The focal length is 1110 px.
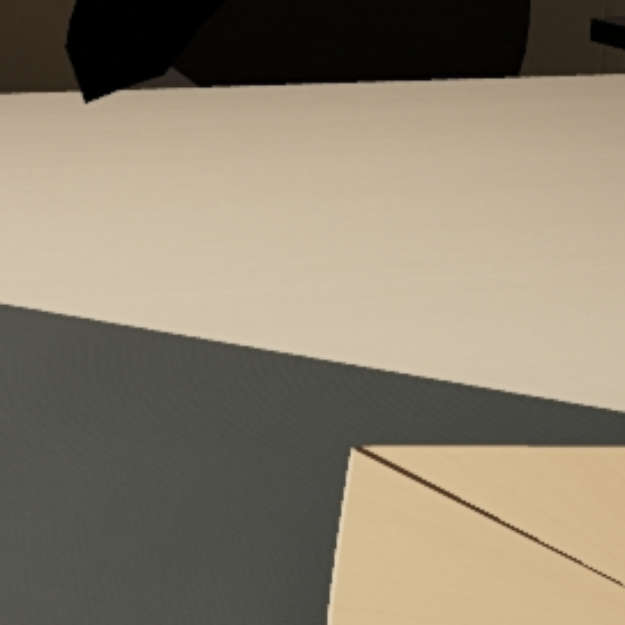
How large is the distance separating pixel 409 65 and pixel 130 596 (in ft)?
3.945

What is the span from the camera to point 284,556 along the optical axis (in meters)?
0.148

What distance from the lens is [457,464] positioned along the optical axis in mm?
103

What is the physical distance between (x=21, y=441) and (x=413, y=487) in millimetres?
97

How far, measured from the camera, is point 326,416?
0.184 meters

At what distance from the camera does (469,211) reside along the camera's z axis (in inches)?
11.56

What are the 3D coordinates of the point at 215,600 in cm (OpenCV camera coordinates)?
(-1.2, 3.6, 14.0)

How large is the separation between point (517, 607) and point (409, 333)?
139 millimetres

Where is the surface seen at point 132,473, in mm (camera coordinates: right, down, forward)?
(-27, 24, 169)

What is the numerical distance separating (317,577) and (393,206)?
0.554 feet

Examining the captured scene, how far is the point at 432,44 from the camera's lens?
51.04 inches

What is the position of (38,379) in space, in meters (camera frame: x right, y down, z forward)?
(-0.048, 0.012, 0.201)

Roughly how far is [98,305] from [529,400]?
3.86 inches

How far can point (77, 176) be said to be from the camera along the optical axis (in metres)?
0.332

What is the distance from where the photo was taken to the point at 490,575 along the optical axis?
87mm

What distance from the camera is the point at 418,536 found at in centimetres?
9.3

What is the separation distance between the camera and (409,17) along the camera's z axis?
128.0 cm
